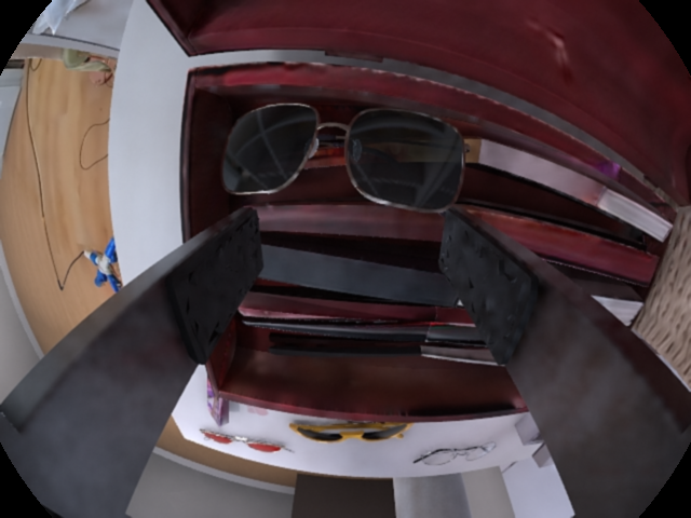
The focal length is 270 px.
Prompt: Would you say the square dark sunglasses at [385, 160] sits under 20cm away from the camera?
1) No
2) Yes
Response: 2)

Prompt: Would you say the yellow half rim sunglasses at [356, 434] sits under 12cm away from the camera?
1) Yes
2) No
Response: 2)

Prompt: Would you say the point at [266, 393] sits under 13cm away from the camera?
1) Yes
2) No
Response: 2)

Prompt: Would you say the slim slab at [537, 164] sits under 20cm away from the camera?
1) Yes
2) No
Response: 1)

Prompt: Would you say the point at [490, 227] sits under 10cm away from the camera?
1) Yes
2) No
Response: 1)

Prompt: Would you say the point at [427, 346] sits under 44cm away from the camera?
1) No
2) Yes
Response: 2)

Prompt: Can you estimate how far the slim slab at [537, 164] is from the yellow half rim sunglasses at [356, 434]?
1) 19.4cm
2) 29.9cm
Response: 2)

